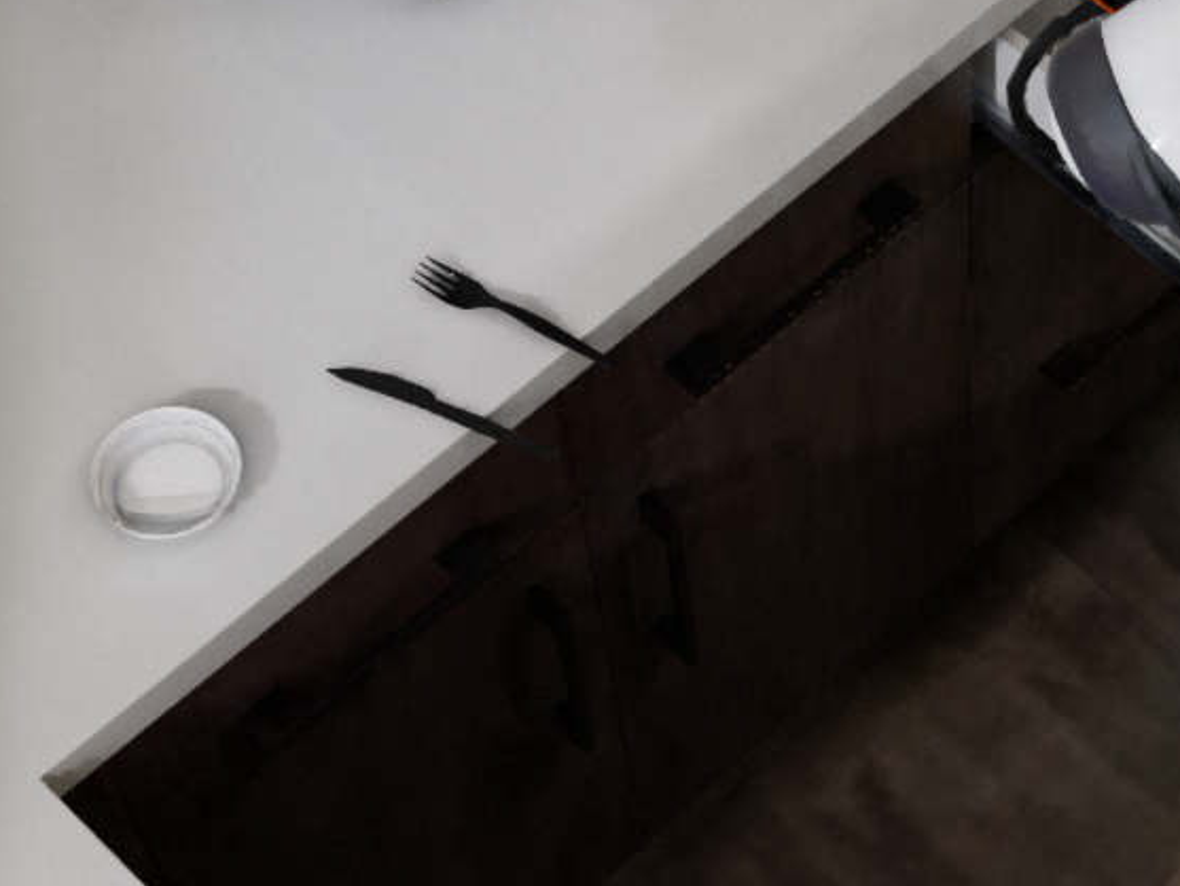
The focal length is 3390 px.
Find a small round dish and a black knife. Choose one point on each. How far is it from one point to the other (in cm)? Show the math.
Small round dish: at (193, 471), depth ≈ 213.3 cm
Black knife: at (363, 380), depth ≈ 216.8 cm
Gap across the image ≈ 11.5 cm
Depth gap = 216.8 - 213.3 = 3.5 cm
Distance = √(gap across the image² + depth gap²) = √(11.5² + 3.5²) = 12.0 cm
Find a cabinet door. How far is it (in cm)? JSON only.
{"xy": [806, 577], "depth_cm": 274.6}
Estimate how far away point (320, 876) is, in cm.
241.7
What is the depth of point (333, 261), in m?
2.219
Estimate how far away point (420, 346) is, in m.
2.186
